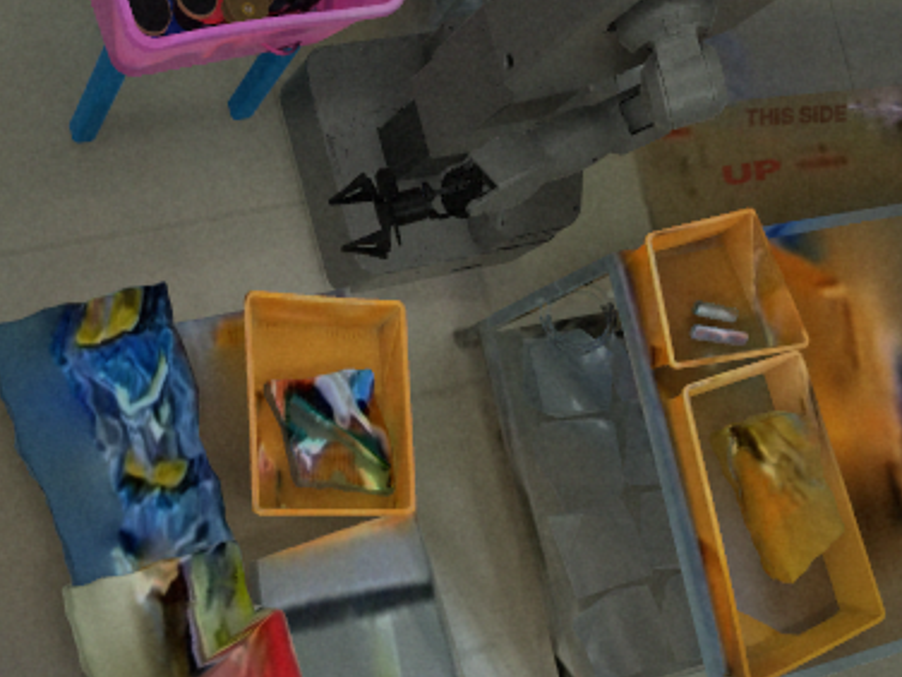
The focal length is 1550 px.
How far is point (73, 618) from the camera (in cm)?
238.3
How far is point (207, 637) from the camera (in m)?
2.46
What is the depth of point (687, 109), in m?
2.38
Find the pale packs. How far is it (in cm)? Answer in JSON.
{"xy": [130, 666], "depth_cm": 240.1}
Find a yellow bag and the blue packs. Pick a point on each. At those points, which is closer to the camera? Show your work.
Yellow bag: pixel (785, 450), depth ≈ 291.8 cm
Blue packs: pixel (130, 466), depth ≈ 246.4 cm
Comparison: 246.4 < 291.8
Answer: blue packs
